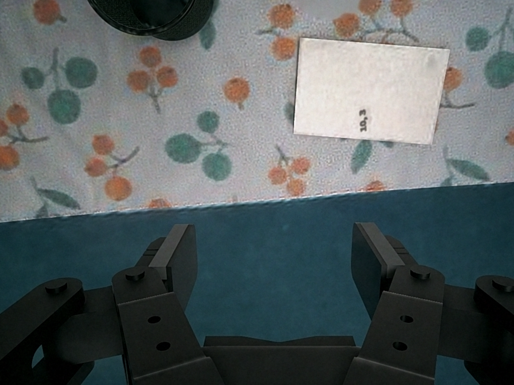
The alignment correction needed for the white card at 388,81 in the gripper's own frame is 4.6 inches right and 2.1 inches up.
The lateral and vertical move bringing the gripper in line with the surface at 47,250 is 9.8 inches left and 5.3 inches down.
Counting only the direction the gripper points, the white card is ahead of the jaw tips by 10.9 inches.
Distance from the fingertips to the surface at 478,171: 14.1 inches.
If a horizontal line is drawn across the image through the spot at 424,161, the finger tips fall below it.
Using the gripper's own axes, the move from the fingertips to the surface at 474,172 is 8.4 inches right, 1.5 inches down and 11.1 inches forward.
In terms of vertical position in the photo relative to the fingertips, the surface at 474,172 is further up.
